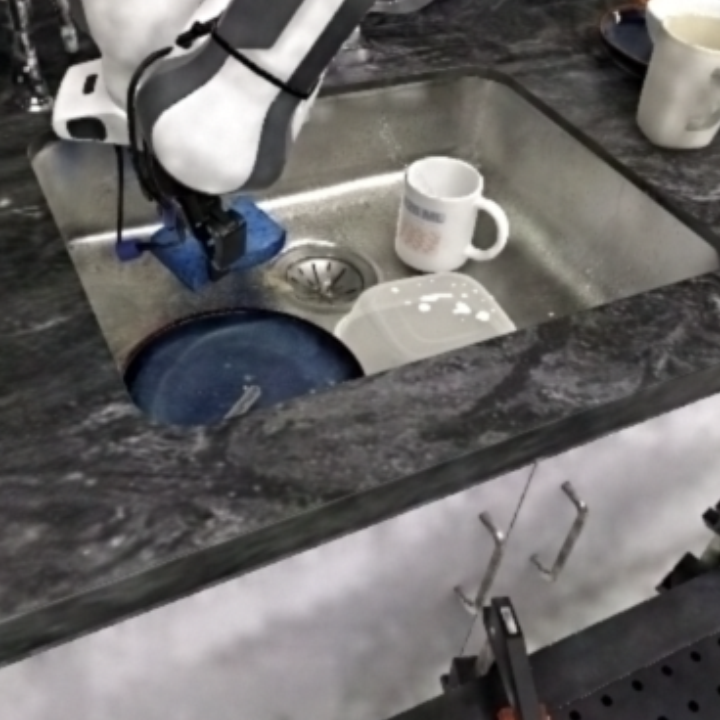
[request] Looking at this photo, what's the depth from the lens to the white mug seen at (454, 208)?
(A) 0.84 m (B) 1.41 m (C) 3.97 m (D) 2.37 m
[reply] (A) 0.84 m
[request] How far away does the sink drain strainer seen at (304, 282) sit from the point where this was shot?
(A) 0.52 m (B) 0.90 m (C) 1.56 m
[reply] (B) 0.90 m
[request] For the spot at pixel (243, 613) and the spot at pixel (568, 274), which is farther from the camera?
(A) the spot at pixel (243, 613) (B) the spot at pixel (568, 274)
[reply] (B) the spot at pixel (568, 274)
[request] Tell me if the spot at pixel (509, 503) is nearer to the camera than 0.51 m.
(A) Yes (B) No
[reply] (B) No
